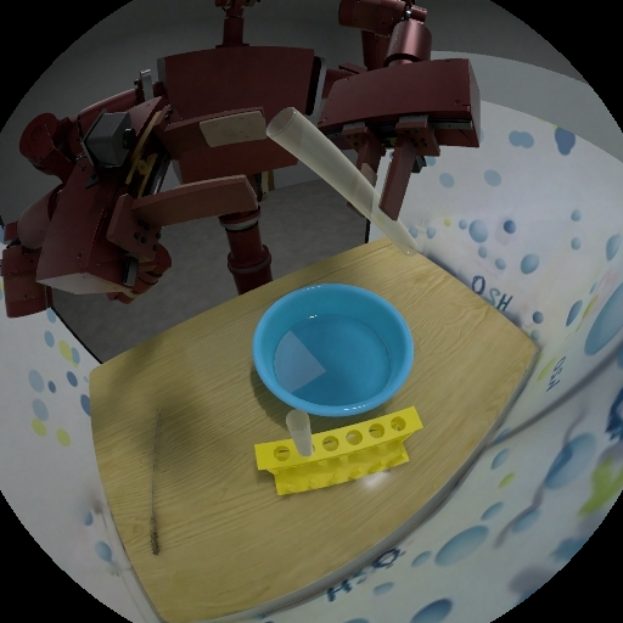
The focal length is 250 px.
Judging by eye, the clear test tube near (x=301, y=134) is 9.6cm from the camera.
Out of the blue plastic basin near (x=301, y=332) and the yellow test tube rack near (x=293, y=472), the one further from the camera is the blue plastic basin.
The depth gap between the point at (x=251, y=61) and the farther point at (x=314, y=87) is 11.6cm.
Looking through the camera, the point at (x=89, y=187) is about 9.5cm away.
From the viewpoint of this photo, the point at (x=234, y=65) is 25.9cm away.
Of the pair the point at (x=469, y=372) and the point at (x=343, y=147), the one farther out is the point at (x=469, y=372).
